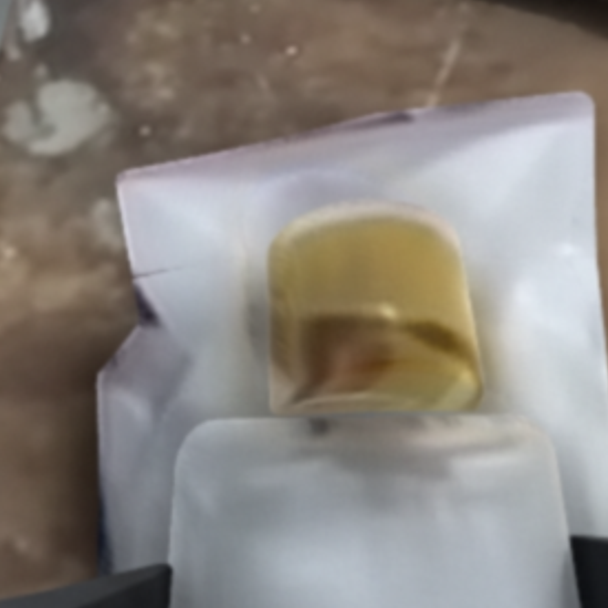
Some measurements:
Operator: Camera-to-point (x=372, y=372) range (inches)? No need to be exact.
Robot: 4 inches.
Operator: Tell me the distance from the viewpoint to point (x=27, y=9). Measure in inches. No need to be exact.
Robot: 7 inches.
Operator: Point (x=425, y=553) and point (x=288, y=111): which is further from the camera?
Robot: Point (x=288, y=111).
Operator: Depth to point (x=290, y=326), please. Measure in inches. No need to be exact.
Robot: 5 inches.
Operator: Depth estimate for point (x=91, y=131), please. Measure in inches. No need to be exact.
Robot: 6 inches.
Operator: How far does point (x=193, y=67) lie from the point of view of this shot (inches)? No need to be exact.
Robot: 7 inches.
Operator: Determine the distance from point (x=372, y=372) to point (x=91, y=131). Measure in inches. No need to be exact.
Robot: 3 inches.
